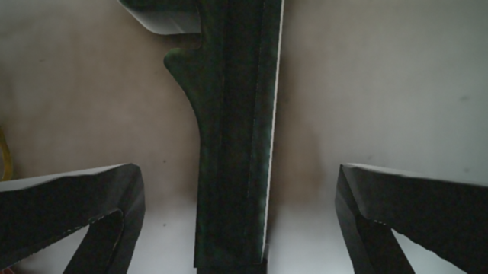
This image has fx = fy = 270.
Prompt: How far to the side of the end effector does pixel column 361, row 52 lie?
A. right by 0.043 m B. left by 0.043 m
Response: A. right by 0.043 m

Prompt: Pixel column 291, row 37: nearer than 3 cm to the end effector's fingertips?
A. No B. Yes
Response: A. No

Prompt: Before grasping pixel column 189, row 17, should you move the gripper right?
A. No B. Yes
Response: A. No

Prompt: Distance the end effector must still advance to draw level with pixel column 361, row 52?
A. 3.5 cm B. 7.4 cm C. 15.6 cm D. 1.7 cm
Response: A. 3.5 cm

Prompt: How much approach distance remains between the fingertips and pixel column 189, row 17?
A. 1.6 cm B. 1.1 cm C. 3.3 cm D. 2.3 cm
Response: C. 3.3 cm

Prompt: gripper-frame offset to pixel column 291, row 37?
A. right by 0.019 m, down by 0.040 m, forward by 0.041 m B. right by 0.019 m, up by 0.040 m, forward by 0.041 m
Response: B. right by 0.019 m, up by 0.040 m, forward by 0.041 m

